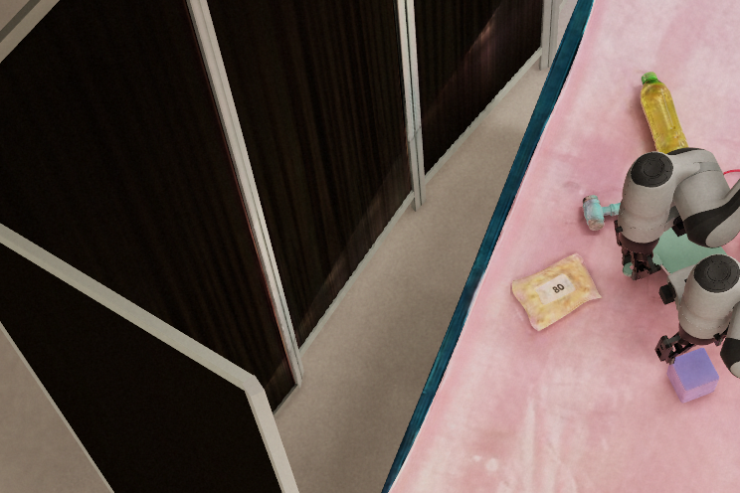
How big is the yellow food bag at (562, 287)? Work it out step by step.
Actual span ≈ 14.4 cm
Endpoints: (523, 306), (589, 275)
Span in pixels = √((589 - 523)² + (306 - 275)²) = 73 px
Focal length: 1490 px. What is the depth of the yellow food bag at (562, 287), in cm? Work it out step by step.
Depth = focal length × actual span / span in pixels = 1490 × 14.4 / 73 = 293.9 cm
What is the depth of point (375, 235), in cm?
367.3
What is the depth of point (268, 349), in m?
3.365
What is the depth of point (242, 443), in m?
2.010
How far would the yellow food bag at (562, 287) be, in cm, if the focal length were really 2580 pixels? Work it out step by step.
Depth = focal length × actual span / span in pixels = 2580 × 14.4 / 73 = 508.9 cm
